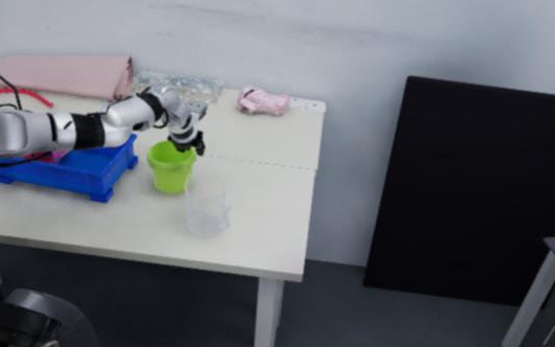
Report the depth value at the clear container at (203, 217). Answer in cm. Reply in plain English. The distance between the lens and the clear container at (203, 217) is 119 cm.
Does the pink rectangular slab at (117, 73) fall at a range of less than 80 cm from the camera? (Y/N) N
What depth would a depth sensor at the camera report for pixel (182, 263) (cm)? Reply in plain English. Measured from the camera, pixel (182, 263) is 118 cm away.
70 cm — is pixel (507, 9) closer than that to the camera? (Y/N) N
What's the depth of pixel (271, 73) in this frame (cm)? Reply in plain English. Relative to the camera, pixel (271, 73) sits at a depth of 179 cm.
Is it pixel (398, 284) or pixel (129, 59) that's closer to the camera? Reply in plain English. Of pixel (398, 284) and pixel (129, 59), the camera is closer to pixel (129, 59).
